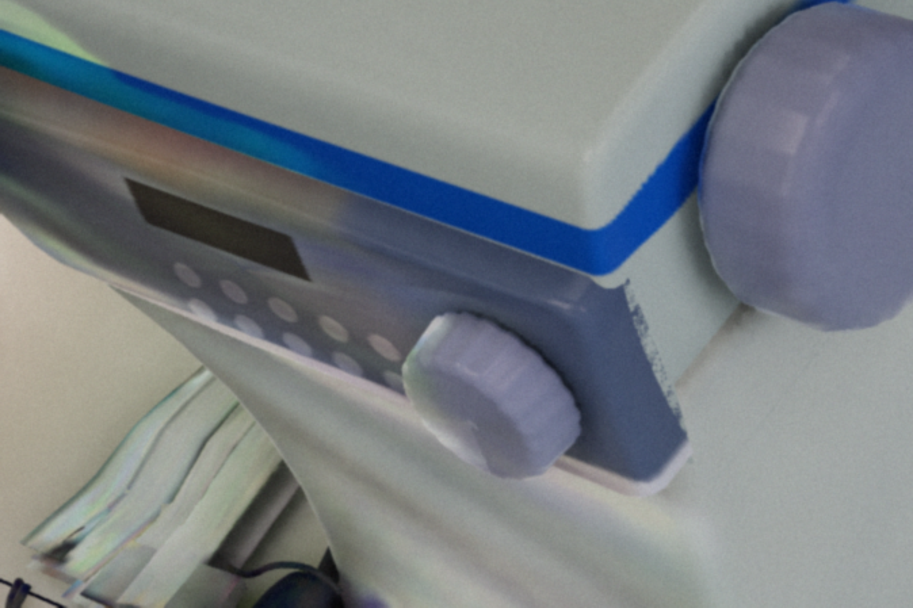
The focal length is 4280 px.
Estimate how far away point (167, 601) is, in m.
1.148
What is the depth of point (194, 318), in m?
1.040
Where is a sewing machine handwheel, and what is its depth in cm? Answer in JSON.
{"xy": [893, 127], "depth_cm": 93.6}
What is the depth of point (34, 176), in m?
1.037
